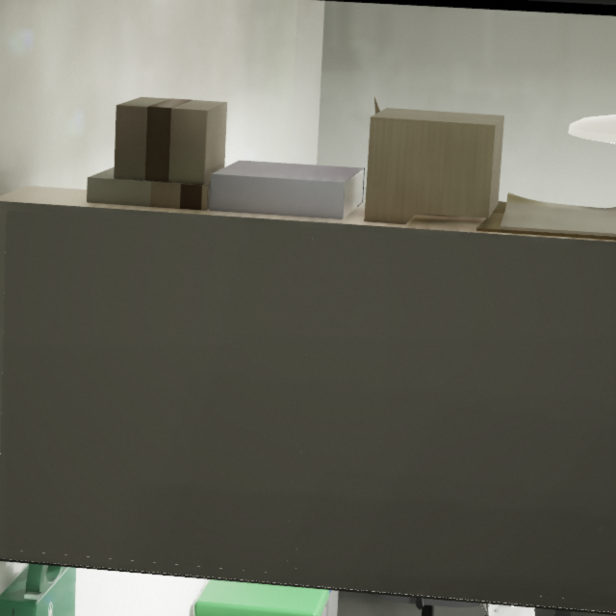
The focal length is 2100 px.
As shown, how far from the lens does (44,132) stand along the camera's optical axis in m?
4.45

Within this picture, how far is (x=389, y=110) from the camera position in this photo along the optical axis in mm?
4172

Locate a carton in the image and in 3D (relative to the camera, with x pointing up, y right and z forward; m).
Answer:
(443, 168), at (0.264, 0.256, 3.983)

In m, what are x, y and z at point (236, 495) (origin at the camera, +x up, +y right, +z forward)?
(-0.366, -0.140, 4.106)

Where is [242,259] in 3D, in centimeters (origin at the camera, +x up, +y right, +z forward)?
(9.3, -12.6, 402.6)

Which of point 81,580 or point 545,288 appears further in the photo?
point 81,580

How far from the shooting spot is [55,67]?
4502mm

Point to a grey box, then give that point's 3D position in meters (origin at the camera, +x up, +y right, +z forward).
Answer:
(256, 188), at (0.231, -0.099, 4.050)

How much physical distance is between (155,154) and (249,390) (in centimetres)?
49.2

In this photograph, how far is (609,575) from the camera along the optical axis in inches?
158.80

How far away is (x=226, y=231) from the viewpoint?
4021mm

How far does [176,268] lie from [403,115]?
20.75 inches

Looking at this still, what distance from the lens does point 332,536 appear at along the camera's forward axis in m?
4.09

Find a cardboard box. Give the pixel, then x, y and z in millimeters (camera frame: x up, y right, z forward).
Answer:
[145, 191], at (227, -315, 4081)

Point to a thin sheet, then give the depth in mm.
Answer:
(573, 218), 4137 mm

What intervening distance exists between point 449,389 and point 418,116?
52.8 cm

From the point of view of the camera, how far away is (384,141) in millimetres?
3993

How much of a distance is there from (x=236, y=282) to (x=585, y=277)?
0.67m

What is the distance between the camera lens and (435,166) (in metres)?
3.98
